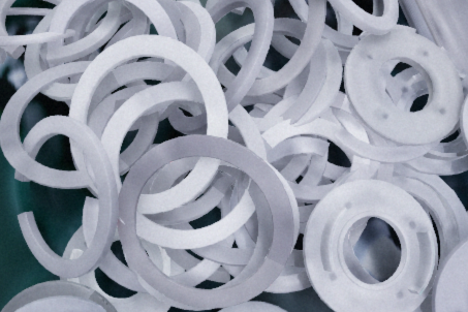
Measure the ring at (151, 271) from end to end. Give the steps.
Real size ≈ 5.0 cm
Opposite edges: (120, 217), (294, 225)
Size in pixels = √((294 − 120)² + (225 − 217)²) = 174 px
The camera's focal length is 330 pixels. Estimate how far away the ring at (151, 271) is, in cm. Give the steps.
Distance from the camera = focal length × real size / size in pixels = 330 × 5.0 / 174 = 9.5 cm
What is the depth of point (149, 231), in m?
0.098
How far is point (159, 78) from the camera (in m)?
0.110
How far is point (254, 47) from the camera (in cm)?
9.3
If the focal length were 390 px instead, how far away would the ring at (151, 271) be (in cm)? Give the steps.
Distance from the camera = focal length × real size / size in pixels = 390 × 5.0 / 174 = 11.2 cm
